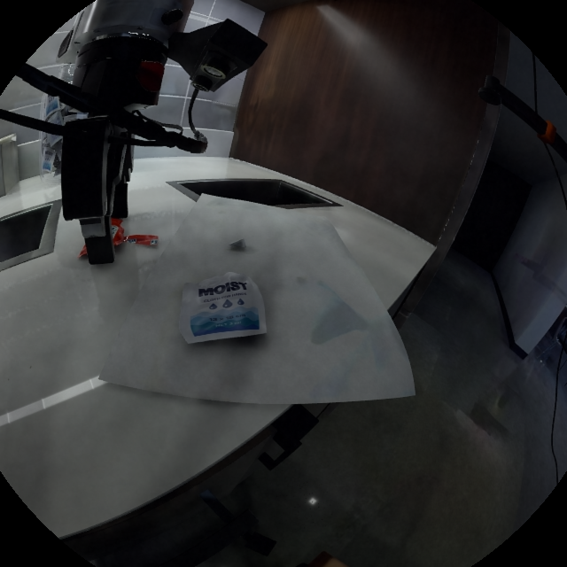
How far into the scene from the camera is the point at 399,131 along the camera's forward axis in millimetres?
378

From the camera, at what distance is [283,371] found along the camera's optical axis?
0.109 meters

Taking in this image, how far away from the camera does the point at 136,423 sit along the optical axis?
0.226ft

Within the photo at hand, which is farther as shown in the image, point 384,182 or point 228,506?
point 228,506

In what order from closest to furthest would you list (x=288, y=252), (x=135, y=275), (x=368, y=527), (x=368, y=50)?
(x=135, y=275) < (x=288, y=252) < (x=368, y=50) < (x=368, y=527)

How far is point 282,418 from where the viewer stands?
131mm

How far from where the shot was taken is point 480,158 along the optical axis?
12.30 inches

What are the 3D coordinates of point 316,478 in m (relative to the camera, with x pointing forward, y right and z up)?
(0.681, 0.129, -0.758)

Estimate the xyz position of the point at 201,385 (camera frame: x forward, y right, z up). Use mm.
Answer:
(91, -36, -45)

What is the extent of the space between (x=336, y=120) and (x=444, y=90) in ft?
0.892

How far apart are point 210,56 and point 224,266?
15.5 centimetres

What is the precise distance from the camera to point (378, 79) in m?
0.352

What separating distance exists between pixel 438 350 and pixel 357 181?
160.2 cm

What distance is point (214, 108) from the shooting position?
0.616 m

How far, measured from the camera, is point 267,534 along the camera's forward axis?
1.525ft

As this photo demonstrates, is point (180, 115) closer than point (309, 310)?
No

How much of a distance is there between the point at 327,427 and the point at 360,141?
1.055 m
